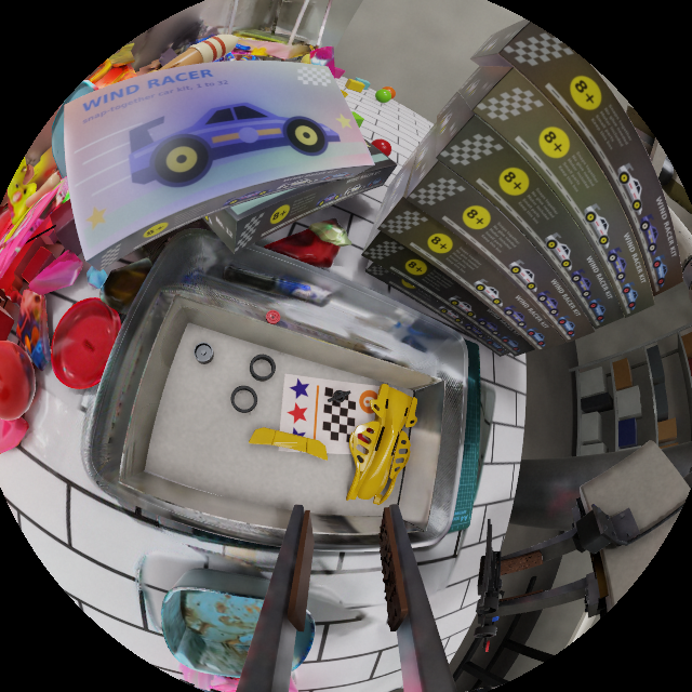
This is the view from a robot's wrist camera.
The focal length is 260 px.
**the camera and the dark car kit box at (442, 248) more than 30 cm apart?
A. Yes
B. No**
B

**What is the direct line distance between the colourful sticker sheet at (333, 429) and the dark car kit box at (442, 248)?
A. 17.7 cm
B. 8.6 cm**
A

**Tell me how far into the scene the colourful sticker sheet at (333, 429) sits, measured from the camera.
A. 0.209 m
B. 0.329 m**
A

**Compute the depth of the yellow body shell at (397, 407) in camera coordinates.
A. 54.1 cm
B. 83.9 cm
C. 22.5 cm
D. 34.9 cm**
C

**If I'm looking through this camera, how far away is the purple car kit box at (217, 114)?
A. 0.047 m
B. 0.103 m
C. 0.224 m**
B

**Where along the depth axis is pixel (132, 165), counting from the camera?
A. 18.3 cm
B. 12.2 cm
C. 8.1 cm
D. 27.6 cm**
C

